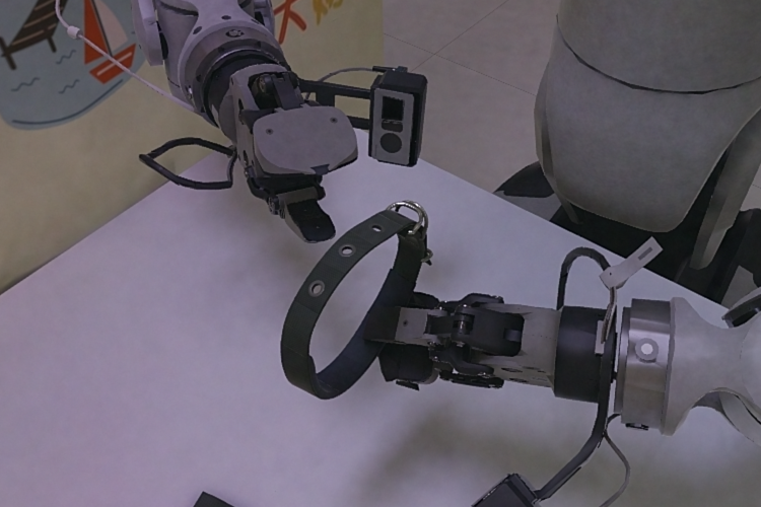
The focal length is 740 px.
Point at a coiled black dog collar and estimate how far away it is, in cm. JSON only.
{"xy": [405, 277], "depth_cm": 48.4}
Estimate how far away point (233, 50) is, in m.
0.519
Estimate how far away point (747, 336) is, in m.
0.385
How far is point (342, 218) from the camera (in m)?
0.779
